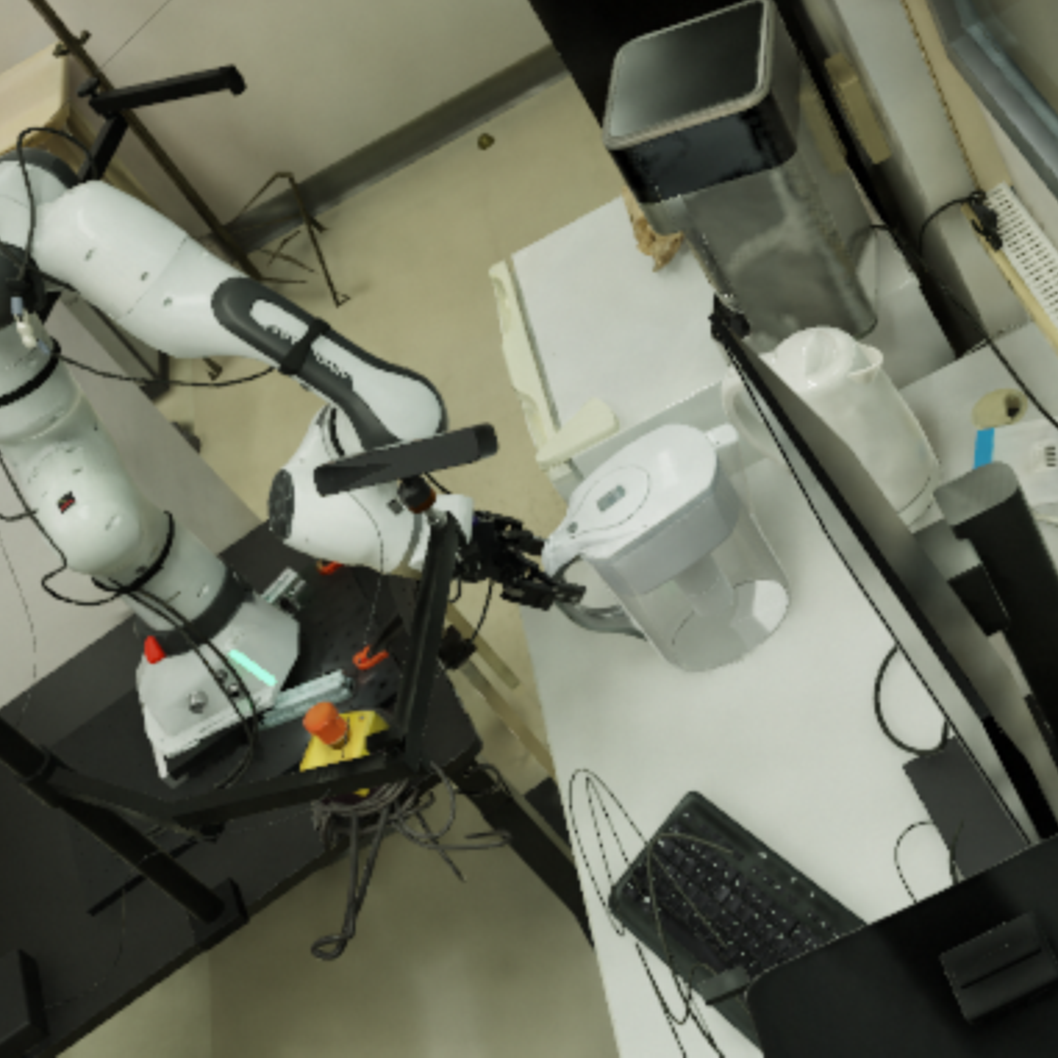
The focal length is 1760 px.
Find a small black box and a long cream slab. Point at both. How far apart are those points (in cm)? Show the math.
Small black box: pixel (1001, 956), depth ~ 107.7 cm
Long cream slab: pixel (531, 381), depth ~ 232.0 cm
Offset in the image plane ~ 59.0 cm
Depth offset = 232.0 - 107.7 = 124.3 cm
Distance = sqrt(offset in the image plane**2 + depth offset**2) = sqrt(59.0**2 + 124.3**2) = 137.6 cm
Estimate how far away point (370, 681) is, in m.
2.097
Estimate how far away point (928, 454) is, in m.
2.048
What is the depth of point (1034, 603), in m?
1.550
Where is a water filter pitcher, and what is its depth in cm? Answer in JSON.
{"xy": [717, 587], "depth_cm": 193.4}
